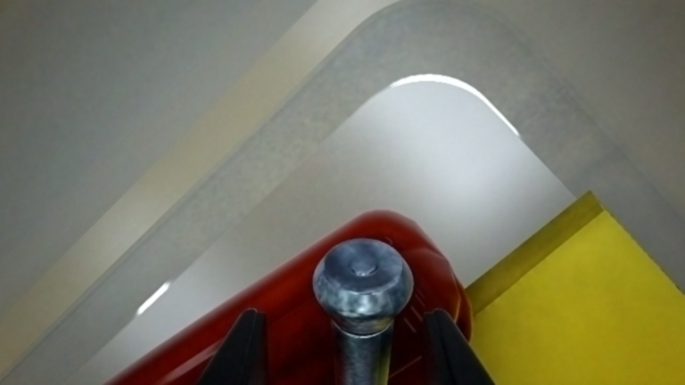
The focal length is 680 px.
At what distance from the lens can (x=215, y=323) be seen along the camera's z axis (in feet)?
0.33

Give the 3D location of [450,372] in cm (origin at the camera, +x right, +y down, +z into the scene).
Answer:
(1.1, 1.9, 7.1)

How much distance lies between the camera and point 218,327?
0.10 m

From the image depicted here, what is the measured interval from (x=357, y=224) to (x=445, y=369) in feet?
0.10

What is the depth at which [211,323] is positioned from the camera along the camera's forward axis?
0.332 feet

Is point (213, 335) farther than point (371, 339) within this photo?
Yes

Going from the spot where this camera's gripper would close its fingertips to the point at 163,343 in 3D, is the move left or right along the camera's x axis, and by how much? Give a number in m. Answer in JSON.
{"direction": "left", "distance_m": 0.029}

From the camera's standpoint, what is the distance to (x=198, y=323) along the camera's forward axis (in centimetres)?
10.4

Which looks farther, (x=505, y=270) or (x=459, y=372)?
(x=505, y=270)

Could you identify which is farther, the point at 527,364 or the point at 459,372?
the point at 527,364

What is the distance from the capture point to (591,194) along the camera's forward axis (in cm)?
10.5

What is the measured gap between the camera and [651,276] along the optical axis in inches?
4.03

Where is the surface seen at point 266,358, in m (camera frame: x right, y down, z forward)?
(-0.009, 0.021, 0.085)

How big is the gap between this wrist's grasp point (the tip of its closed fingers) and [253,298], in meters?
0.02

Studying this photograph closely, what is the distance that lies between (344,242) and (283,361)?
25mm

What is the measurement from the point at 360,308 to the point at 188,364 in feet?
0.14

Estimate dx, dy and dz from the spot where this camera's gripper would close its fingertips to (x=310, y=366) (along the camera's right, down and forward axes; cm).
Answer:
(-0.5, 0.3, 0.5)

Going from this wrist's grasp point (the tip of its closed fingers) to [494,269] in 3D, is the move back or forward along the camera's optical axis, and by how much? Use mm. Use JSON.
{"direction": "forward", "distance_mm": 25}

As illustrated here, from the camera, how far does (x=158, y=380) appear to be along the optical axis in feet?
0.33

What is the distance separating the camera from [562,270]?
102mm

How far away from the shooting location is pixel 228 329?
99 mm

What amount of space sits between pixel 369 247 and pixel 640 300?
0.171 feet

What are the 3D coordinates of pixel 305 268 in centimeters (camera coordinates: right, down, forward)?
(-0.5, 1.1, 9.7)
